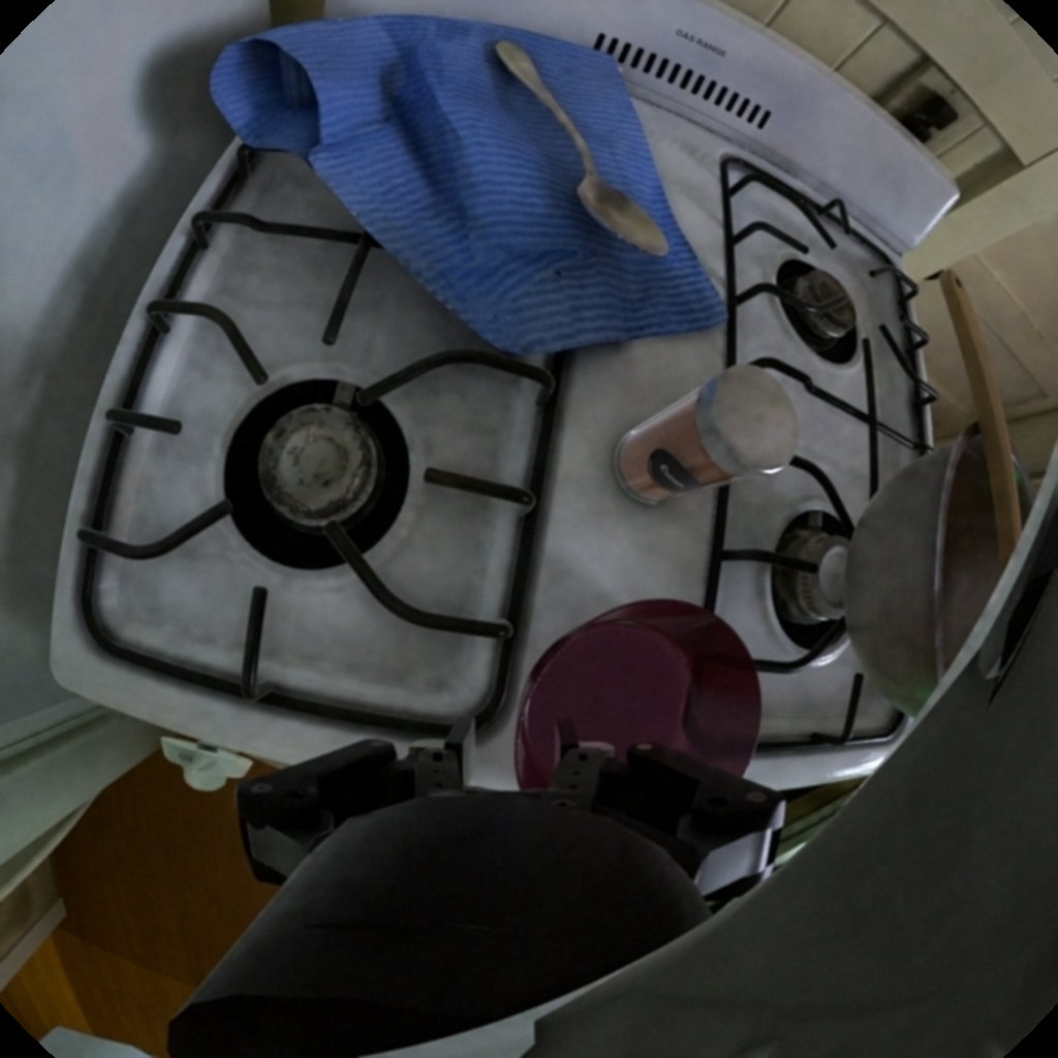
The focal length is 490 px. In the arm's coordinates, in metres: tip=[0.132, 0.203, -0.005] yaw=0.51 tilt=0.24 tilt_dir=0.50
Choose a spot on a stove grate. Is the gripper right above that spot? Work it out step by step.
Stove grate: pixel (730, 347)
Where the gripper would land: (499, 716)
Gap right in the image: about 0.145 m
Gap up in the image: about 0.209 m
Image right, in the arm's axes = (cos(yaw), sin(yaw)) = (cos(0.51), sin(0.51)) = (0.873, 0.488)
Image up, in the arm's axes = (-sin(yaw), cos(yaw)) = (-0.488, 0.873)
Move = gap right * image right + gap up * image up = 0.145 * (0.873, 0.488) + 0.209 * (-0.488, 0.873) = (0.025, 0.253) m
New position = tip + move = (0.132, 0.203) + (0.025, 0.253) = (0.157, 0.456) m
Length of the move = sqrt(0.025^2 + 0.253^2) = 0.254 m
Lined up (within 0.02 m)? 0.254 >= 0.02, so no
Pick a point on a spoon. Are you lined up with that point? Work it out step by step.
Spoon: pixel (600, 194)
Where the gripper would land: (499, 716)
Gap right in the image: about 0.045 m
Gap up in the image: about 0.271 m
Image right, in the arm's axes = (cos(yaw), sin(yaw)) = (cos(0.51), sin(0.51)) = (0.873, 0.488)
Image up, in the arm's axes = (-sin(yaw), cos(yaw)) = (-0.488, 0.873)
Move = gap right * image right + gap up * image up = 0.045 * (0.873, 0.488) + 0.271 * (-0.488, 0.873) = (-0.093, 0.259) m
New position = tip + move = (0.132, 0.203) + (-0.093, 0.259) = (0.039, 0.462) m
Length of the move = sqrt((-0.093)^2 + 0.259^2) = 0.275 m
Lined up (within 0.02 m)? 0.275 >= 0.02, so no
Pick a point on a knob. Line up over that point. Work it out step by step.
Knob: pixel (213, 767)
Where the gripper would land: (499, 716)
Gap right in the image: about -0.161 m
Gap up in the image: about -0.045 m
Image right, in the arm's axes = (cos(yaw), sin(yaw)) = (cos(0.51), sin(0.51)) = (0.873, 0.488)
Image up, in the arm's axes = (-sin(yaw), cos(yaw)) = (-0.488, 0.873)
Move = gap right * image right + gap up * image up = -0.161 * (0.873, 0.488) + (-0.045) * (-0.488, 0.873) = (-0.119, -0.118) m
New position = tip + move = (0.132, 0.203) + (-0.119, -0.118) = (0.013, 0.085) m
Length of the move = sqrt((-0.119)^2 + (-0.118)^2) = 0.168 m
Lined up before moving (within 0.02 m)? 0.168 >= 0.02, so no
